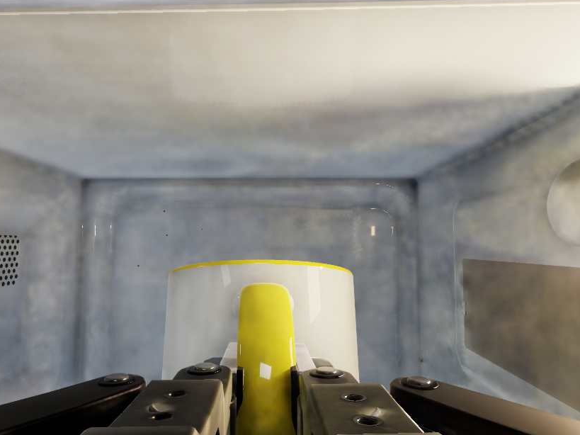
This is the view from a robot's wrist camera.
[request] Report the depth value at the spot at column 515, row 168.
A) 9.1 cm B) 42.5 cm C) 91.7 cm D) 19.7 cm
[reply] D
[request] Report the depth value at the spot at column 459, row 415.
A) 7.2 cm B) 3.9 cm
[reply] A
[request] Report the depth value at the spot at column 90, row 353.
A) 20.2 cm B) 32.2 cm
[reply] B
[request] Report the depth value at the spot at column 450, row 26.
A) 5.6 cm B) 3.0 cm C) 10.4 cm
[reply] C
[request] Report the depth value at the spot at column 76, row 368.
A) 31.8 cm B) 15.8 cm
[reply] A
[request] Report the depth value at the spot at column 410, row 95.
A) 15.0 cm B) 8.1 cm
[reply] A
